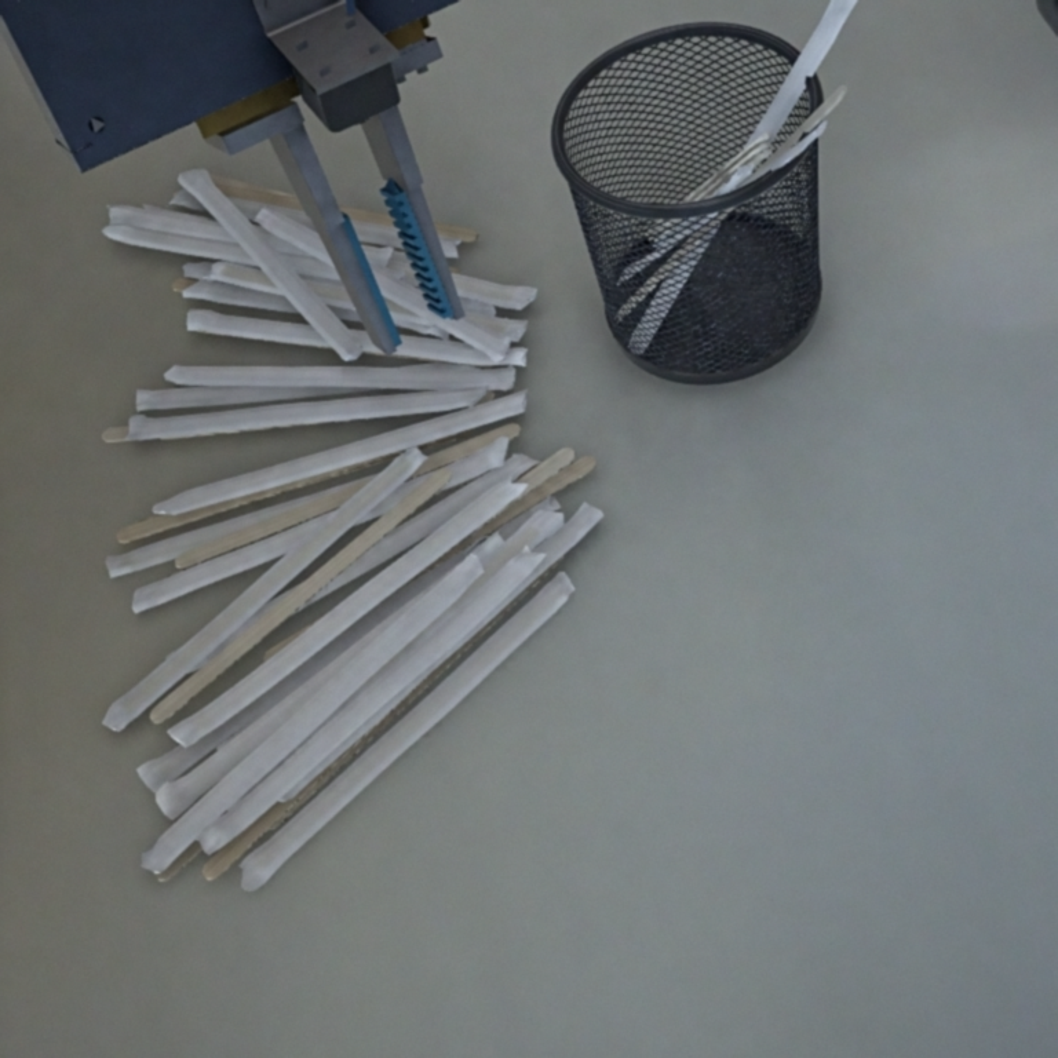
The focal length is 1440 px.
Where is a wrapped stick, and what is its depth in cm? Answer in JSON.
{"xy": [289, 280], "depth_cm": 60.2}
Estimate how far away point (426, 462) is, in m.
0.543
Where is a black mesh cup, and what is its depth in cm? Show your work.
Location: (699, 343)
Opposite edges: (661, 27), (731, 381)
Apparent size = √((731 − 661)² + (381 − 27)²) = 361 px
Real size ≈ 12.8 cm
Distance from the camera = focal length × real size / apparent size = 1440 × 12.8 / 361 = 51.1 cm
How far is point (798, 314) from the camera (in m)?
0.527
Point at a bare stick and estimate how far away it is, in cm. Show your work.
Location: (172, 700)
Opposite edges: (152, 720), (450, 469)
Apparent size = √((450 − 152)² + (720 − 469)²) = 390 px
Real size ≈ 14.0 cm
Distance from the camera = focal length × real size / apparent size = 1440 × 14.0 / 390 = 51.7 cm
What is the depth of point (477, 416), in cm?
54.6
